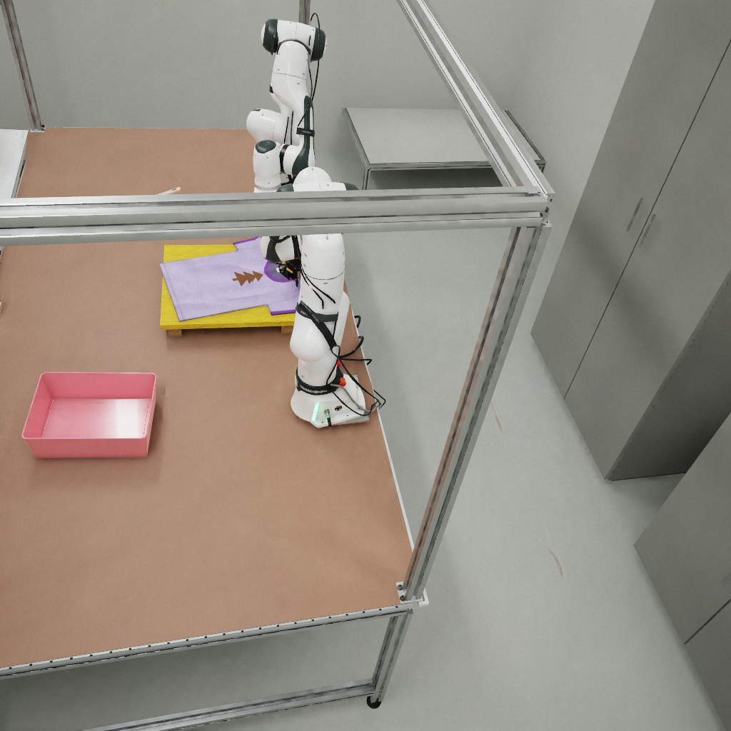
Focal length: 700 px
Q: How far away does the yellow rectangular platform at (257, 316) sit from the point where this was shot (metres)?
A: 2.31 meters.
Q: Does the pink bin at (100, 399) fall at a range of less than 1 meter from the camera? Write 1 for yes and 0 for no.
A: 0
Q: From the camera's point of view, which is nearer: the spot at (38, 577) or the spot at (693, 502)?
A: It looks like the spot at (38, 577) is nearer.
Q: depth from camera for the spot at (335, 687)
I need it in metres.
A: It's 2.15 meters away.
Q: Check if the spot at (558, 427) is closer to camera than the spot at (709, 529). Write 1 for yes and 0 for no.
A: 0
